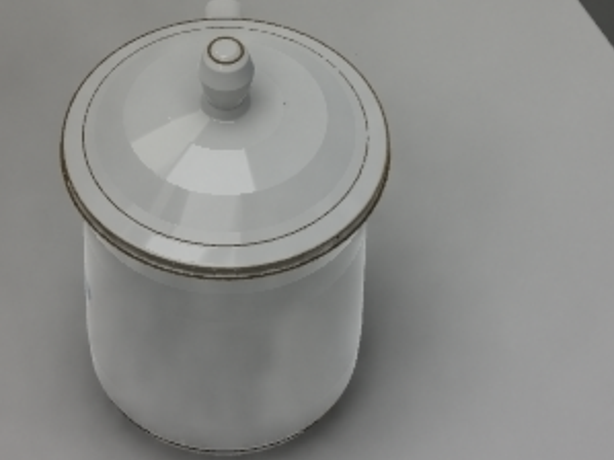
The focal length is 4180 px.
(1) Is the spot at pixel 276,5 less than 200 centimetres out from the lens?
Solution: Yes
(2) Estimate the real-world distance between the spot at pixel 276,5 and the spot at pixel 551,288. No need to be exact.
Solution: Around 14 centimetres, point to point.
(3) Quick one: depth of the white lid at 204,165? No need to be exact.
Solution: Somewhere near 113 centimetres.
